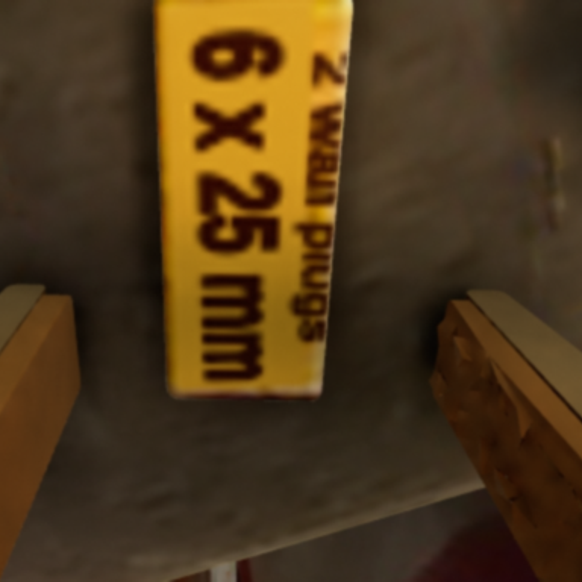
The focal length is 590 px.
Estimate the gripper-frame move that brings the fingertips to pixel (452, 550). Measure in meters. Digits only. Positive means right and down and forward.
(0.06, 0.09, 0.06)
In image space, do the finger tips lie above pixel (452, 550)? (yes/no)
Yes.
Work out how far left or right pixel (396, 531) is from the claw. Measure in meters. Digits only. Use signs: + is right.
0.05
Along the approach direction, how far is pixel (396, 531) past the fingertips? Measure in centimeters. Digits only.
8
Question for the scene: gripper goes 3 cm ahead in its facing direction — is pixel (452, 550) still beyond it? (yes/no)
Yes.
